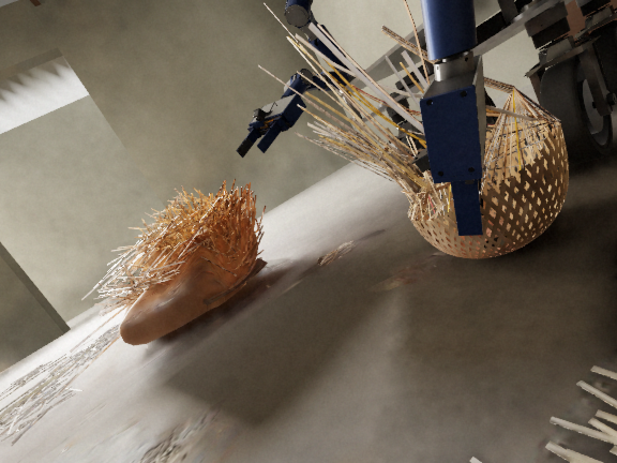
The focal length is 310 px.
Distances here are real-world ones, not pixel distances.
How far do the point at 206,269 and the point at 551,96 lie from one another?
794mm

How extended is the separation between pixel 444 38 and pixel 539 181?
20.1 centimetres

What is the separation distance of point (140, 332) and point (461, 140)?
3.035ft

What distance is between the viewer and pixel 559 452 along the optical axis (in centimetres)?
20.3

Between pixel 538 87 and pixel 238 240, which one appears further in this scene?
pixel 238 240

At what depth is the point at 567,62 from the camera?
1.612 ft

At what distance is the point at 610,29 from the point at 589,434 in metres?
0.86

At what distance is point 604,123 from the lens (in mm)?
550

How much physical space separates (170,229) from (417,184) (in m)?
0.58

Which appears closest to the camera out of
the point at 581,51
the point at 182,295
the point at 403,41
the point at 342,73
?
the point at 403,41

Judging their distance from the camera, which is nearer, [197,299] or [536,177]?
[536,177]

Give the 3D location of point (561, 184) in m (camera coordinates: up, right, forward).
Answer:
(0.056, 0.304, 0.370)

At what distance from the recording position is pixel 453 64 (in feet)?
0.96

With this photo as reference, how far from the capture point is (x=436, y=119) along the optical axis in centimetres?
27.3

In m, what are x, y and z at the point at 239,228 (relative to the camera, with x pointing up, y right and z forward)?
(0.006, -0.189, 0.829)

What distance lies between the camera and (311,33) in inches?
37.35

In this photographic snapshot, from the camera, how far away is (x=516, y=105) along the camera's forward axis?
39.2 cm

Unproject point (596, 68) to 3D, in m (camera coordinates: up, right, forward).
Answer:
(0.255, 0.449, 0.482)

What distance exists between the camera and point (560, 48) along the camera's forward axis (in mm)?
492

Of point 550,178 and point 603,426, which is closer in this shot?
point 603,426

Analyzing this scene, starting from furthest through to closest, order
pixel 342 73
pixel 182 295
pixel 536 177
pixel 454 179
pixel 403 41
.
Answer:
pixel 342 73 → pixel 182 295 → pixel 403 41 → pixel 536 177 → pixel 454 179

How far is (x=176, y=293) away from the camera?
0.81 metres
